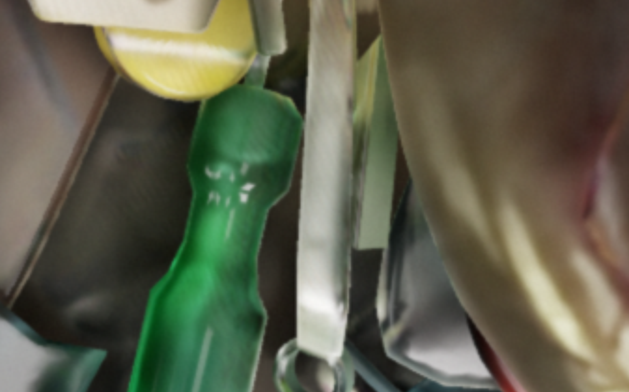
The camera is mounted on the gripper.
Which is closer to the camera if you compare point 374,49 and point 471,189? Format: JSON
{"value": "point 471,189"}
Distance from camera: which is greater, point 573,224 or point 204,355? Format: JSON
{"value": "point 204,355"}
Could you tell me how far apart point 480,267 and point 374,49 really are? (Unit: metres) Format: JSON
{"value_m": 0.054}
